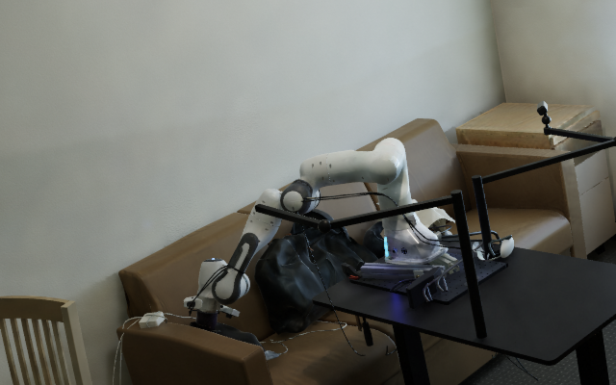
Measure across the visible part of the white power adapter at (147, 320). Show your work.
Actual size: about 9.3 cm
Edges: (138, 322), (164, 317)
Size in pixels = sqrt((164 - 138)^2 + (322 - 317)^2) = 26 px
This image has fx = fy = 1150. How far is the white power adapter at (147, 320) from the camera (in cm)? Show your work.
Distance = focal length * actual size / size in pixels = 1150 * 9.3 / 26 = 411.3 cm
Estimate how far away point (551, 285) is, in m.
3.627
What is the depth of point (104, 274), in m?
4.215
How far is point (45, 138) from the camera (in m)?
3.995
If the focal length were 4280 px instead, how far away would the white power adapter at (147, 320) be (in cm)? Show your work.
Distance = focal length * actual size / size in pixels = 4280 * 9.3 / 26 = 1530.9 cm
